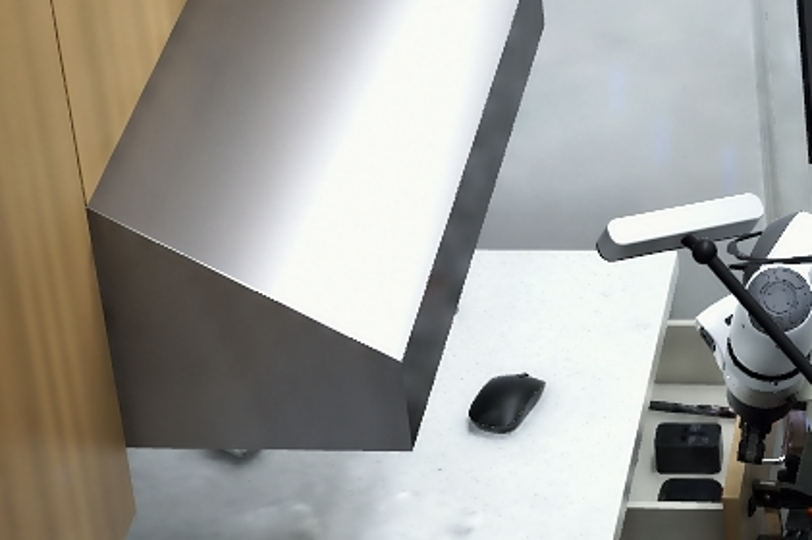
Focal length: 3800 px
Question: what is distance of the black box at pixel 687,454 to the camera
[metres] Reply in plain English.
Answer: The camera sees the black box at pixel 687,454 at a depth of 4.38 m.

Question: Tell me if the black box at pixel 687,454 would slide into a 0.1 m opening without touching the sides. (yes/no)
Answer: yes

